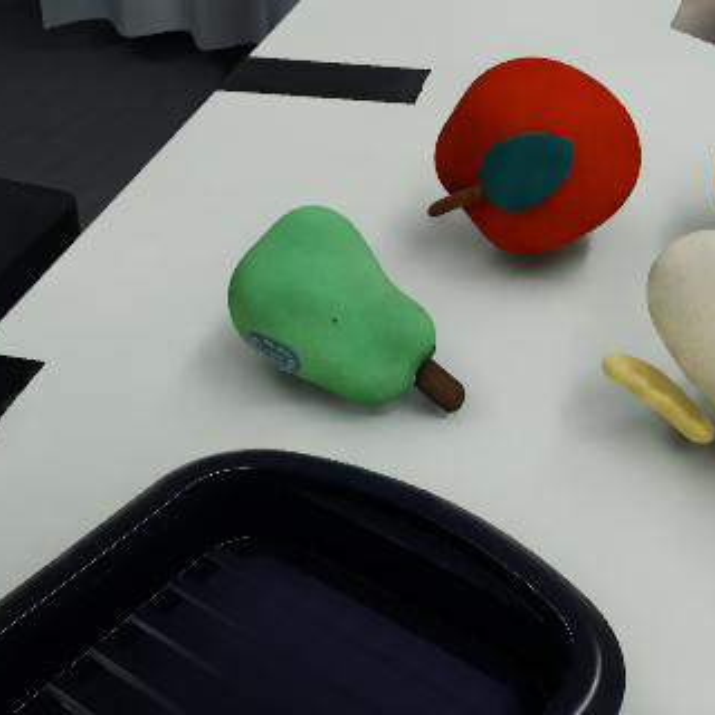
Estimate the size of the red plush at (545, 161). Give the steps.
Actual size ≈ 8.1 cm
Opposite edges: (449, 116), (627, 200)
Size in pixels = √((627 - 449)² + (200 - 116)²) = 197 px
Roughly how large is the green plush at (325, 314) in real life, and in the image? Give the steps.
Actual size ≈ 7.8 cm
Opposite edges: (261, 238), (395, 397)
Size in pixels = √((395 - 261)² + (397 - 238)²) = 208 px
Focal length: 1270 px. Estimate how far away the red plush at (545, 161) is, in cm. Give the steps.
Distance from the camera = focal length × actual size / size in pixels = 1270 × 8.1 / 197 = 52.2 cm
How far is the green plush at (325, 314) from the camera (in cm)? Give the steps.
Distance from the camera = focal length × actual size / size in pixels = 1270 × 7.8 / 208 = 47.6 cm
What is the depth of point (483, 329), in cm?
50.9
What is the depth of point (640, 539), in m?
0.407
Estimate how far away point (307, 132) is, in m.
0.669
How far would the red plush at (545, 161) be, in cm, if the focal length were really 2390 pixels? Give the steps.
Distance from the camera = focal length × actual size / size in pixels = 2390 × 8.1 / 197 = 98.3 cm
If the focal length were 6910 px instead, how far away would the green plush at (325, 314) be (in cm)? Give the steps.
Distance from the camera = focal length × actual size / size in pixels = 6910 × 7.8 / 208 = 259.1 cm
